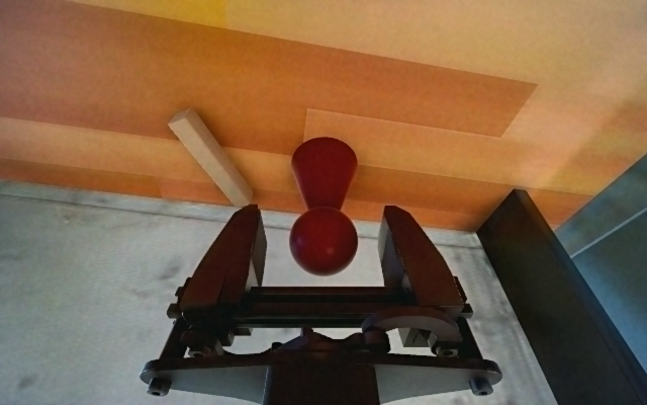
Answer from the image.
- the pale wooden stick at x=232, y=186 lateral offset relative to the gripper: Left: 2.1in
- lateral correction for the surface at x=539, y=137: Right
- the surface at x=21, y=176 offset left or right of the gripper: Left: 7.5in
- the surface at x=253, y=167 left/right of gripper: Left
